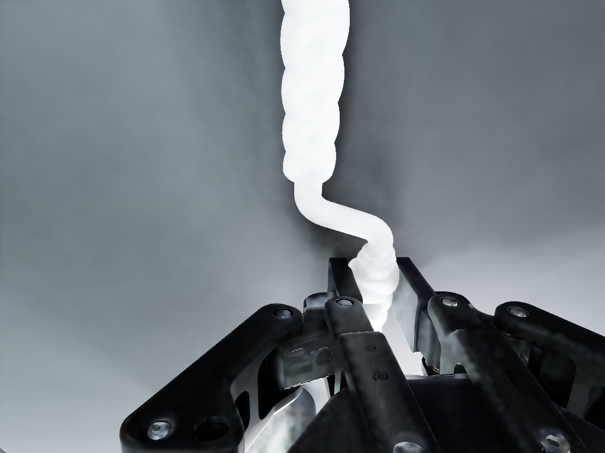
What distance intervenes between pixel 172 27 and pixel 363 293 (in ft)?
0.36

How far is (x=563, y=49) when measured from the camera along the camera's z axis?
0.12 metres

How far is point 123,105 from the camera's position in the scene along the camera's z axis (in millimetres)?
125

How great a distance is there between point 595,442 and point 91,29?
0.494 feet

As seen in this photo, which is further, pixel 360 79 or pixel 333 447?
pixel 360 79

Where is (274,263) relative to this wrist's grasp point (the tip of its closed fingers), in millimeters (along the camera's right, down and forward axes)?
(-39, -6, 6)

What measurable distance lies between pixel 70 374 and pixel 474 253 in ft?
0.77

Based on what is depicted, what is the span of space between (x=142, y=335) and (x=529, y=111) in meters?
0.20

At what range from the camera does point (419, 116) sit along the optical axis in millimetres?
129

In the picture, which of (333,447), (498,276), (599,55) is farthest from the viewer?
(498,276)

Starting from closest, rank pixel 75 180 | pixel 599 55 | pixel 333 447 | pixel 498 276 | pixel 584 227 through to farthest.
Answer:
pixel 333 447, pixel 599 55, pixel 75 180, pixel 584 227, pixel 498 276

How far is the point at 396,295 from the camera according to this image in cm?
16.0

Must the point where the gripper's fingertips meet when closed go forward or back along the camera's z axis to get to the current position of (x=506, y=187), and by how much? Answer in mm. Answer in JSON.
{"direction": "back", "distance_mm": 21}

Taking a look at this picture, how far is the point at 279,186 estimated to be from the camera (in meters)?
0.15

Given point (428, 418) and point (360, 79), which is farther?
point (360, 79)

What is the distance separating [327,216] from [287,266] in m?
0.05

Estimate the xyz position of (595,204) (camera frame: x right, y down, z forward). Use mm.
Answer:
(112, -8, 156)

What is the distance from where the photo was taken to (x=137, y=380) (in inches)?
9.85

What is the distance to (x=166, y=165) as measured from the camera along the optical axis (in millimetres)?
141

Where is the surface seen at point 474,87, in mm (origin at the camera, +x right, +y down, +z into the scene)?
(52, -42, 123)

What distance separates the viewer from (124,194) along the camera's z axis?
0.15 meters

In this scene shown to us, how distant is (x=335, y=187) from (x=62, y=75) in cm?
9.2

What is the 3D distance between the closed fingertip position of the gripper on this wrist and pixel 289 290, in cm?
3.9

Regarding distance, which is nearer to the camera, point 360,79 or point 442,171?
point 360,79

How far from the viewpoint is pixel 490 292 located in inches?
7.62

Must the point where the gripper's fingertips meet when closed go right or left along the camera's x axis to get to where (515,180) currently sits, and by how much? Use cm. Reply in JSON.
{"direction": "right", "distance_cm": 5.0}

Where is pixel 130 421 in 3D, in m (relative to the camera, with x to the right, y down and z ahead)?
(-0.033, 0.038, 0.079)
